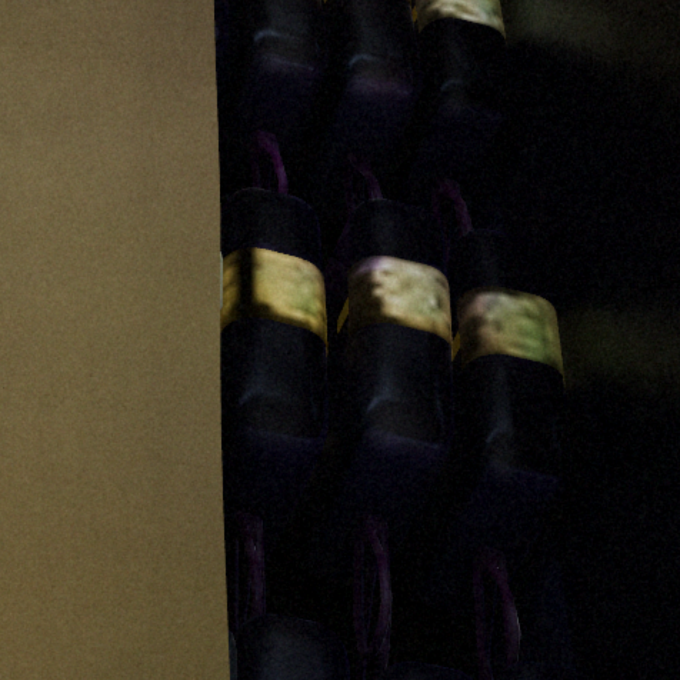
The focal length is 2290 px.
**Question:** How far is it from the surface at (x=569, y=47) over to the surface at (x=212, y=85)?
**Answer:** 9 cm

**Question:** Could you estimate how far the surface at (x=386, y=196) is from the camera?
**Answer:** 64 cm

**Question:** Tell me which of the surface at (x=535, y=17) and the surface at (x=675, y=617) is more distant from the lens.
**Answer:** the surface at (x=535, y=17)

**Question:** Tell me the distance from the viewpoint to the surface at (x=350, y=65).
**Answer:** 61 cm

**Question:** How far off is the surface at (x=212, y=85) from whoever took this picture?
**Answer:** 57 cm

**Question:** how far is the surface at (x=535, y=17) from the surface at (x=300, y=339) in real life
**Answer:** 15 cm

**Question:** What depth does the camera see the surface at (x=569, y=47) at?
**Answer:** 59 cm

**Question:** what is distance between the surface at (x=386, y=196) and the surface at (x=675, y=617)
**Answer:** 20 cm

